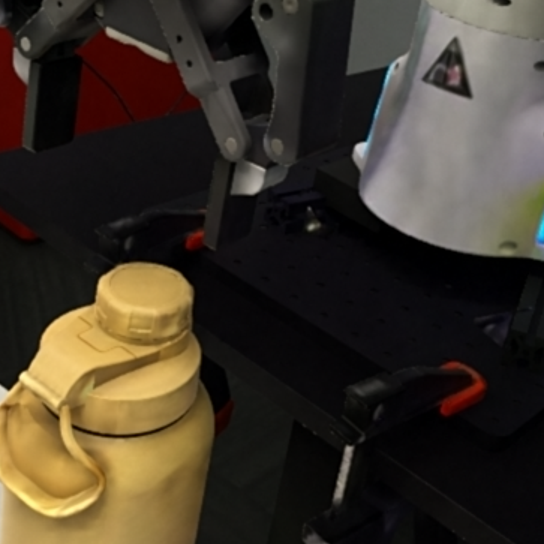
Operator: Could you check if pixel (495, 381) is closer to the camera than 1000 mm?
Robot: Yes.
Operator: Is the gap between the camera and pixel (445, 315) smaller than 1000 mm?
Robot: Yes.
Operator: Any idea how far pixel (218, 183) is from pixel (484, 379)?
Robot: 294 mm.
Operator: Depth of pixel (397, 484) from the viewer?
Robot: 547 mm.
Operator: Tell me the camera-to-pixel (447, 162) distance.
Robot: 633 mm.
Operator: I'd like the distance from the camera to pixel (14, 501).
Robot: 454 mm.
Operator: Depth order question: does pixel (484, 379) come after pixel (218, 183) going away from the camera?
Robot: Yes.
